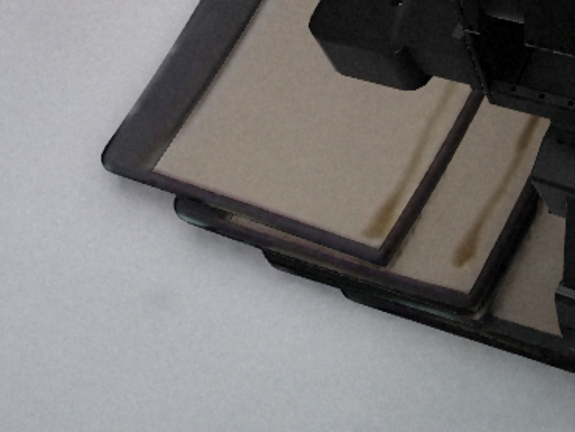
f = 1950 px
Is distance camera to the black-edged panel at (550, 356) smaller than 40 centimetres?
no

distance from camera to the point at (239, 237)? Round it.
approx. 90 centimetres

The point at (120, 127) — depth? Round it.
approx. 95 centimetres

From the camera, how far is the point at (407, 125)? Round it.
approx. 90 centimetres

distance from camera to the point at (387, 208)? Round it.
approx. 88 centimetres

Compute the depth of the point at (226, 67) in camera coordinates. Round it.
approx. 95 centimetres

If I'm looking through this camera, how far away is the point at (148, 109)? Round it.
approx. 95 centimetres

What's the distance to the point at (472, 289) from the camera position? Round it.
approx. 85 centimetres

